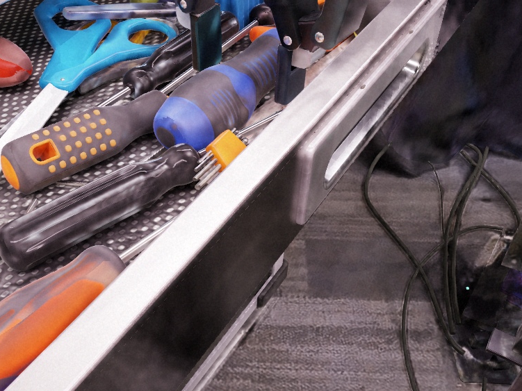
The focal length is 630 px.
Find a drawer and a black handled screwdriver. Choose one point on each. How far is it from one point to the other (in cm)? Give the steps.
Drawer: at (142, 332), depth ≈ 22.1 cm
Black handled screwdriver: at (49, 219), depth ≈ 29.3 cm
Gap in the image plane ≈ 6.4 cm
Depth gap = 29.3 − 22.1 = 7.2 cm
Straight-line distance = √(gap in the image plane² + depth gap²) = √(6.4² + 7.2²) = 9.6 cm
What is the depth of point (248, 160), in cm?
27.2
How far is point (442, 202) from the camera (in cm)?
145.3
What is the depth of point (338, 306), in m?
1.245
